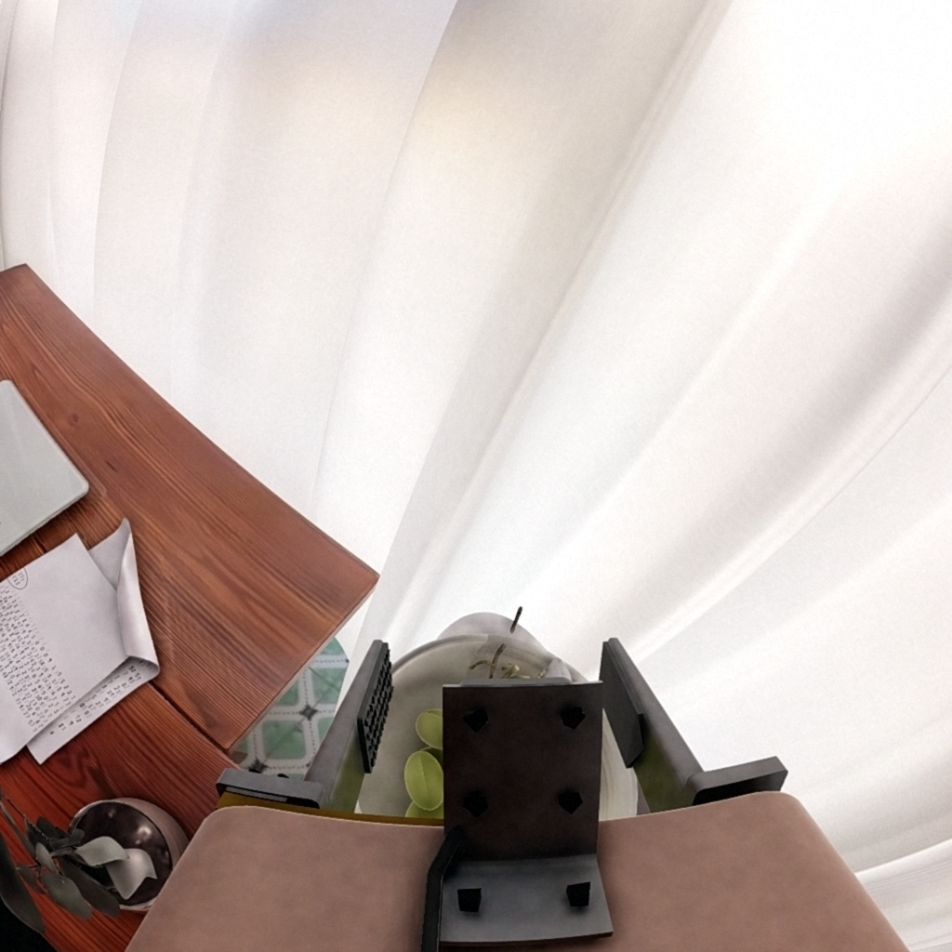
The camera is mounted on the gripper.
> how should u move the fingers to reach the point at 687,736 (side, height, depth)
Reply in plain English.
Roughly 9 inches right, 10 inches down and 9 inches forward.
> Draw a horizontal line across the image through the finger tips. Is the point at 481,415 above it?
Yes.
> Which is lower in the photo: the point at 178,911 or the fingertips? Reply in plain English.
In the photo, the point at 178,911 appears lower than the fingertips.
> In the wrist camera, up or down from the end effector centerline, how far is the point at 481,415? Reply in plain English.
Nudge it 4 inches up.
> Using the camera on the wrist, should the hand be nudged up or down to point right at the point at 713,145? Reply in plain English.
Should be up.
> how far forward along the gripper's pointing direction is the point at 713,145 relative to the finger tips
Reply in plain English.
5 inches or so.
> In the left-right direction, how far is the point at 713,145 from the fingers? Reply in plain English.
About 6 inches right, I think.
